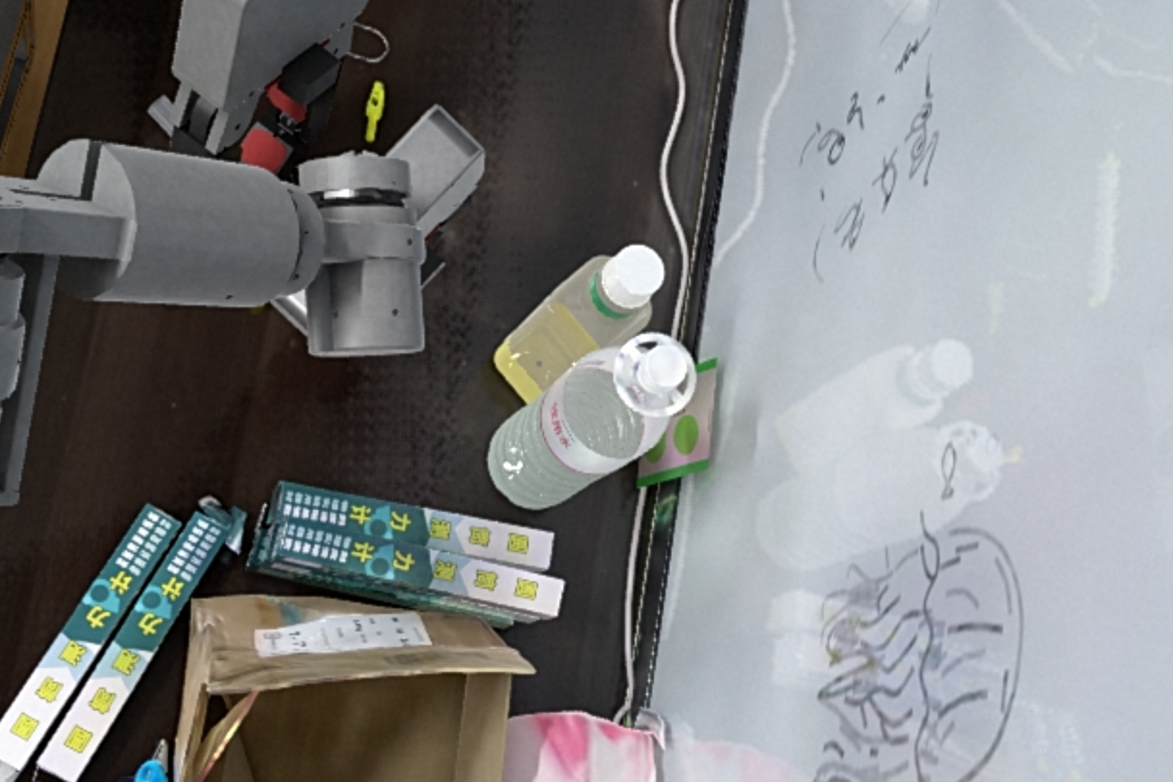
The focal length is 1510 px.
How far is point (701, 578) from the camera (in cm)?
123.0
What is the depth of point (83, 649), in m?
1.133
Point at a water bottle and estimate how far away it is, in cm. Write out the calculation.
Pixel: (614, 421)
Edges: (559, 378), (628, 463)
Size in the image = √((628 − 559)² + (463 − 378)²) = 109 px
Actual size ≈ 8.1 cm
Distance = focal length × actual size ÷ size in the image = 1510 × 8.1 ÷ 109 = 112.2 cm
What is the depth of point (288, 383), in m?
1.253
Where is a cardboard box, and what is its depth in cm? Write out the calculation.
Pixel: (317, 773)
Edges: (179, 723), (505, 735)
Size in the image = √((505 − 179)² + (735 − 723)²) = 326 px
Actual size ≈ 24.1 cm
Distance = focal length × actual size ÷ size in the image = 1510 × 24.1 ÷ 326 = 111.6 cm
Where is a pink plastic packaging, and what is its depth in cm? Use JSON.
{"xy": [568, 765], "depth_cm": 118.0}
